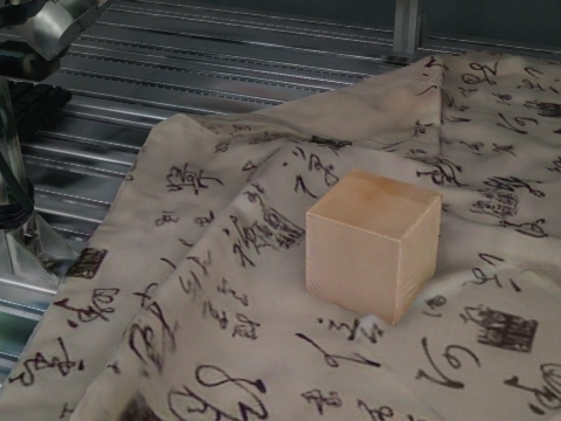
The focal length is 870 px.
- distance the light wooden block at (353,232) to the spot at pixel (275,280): 77 mm
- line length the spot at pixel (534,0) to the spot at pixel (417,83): 226 mm
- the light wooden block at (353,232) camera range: 481 mm
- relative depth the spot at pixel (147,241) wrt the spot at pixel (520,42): -301 mm
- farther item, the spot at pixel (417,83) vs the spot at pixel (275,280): The spot at pixel (417,83)
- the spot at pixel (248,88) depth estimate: 788 mm
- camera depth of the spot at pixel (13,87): 740 mm
